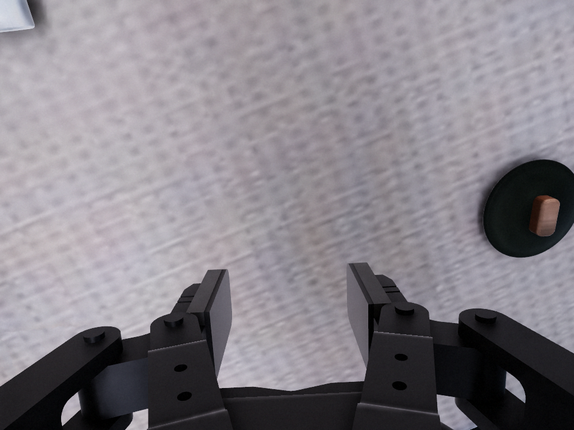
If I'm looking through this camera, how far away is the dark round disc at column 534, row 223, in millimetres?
~246 mm.

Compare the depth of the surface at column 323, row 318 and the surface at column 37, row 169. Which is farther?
The surface at column 323, row 318.

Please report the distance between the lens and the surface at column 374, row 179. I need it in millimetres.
~247 mm.

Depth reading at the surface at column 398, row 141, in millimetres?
~242 mm.

